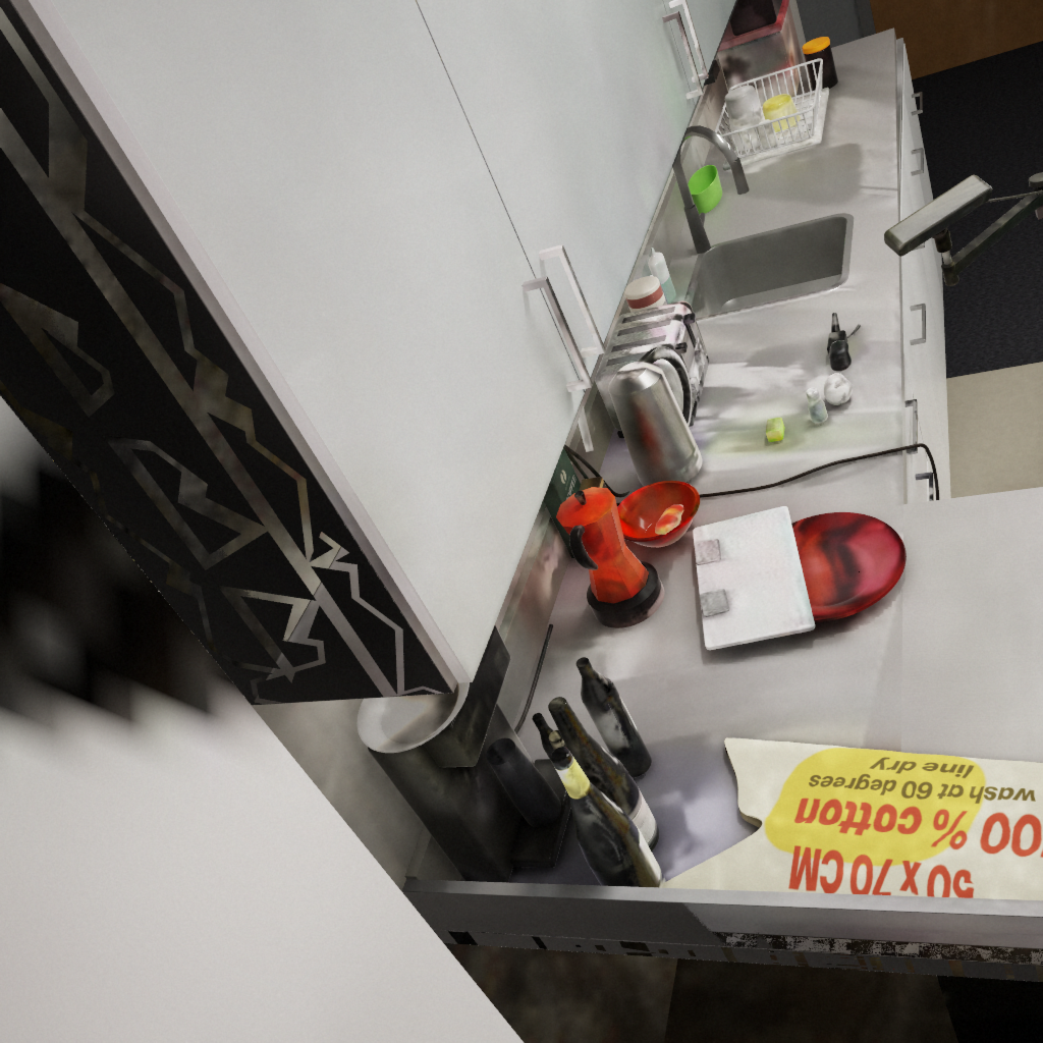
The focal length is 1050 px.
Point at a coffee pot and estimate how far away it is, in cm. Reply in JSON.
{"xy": [582, 514], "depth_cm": 170.8}
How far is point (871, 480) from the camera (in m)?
1.844
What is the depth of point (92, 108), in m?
0.753
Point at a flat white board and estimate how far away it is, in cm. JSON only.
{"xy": [735, 553], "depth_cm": 179.2}
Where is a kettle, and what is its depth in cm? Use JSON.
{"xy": [643, 426], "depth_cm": 197.6}
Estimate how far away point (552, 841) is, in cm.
148.7
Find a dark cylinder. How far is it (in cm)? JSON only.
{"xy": [516, 768], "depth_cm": 143.8}
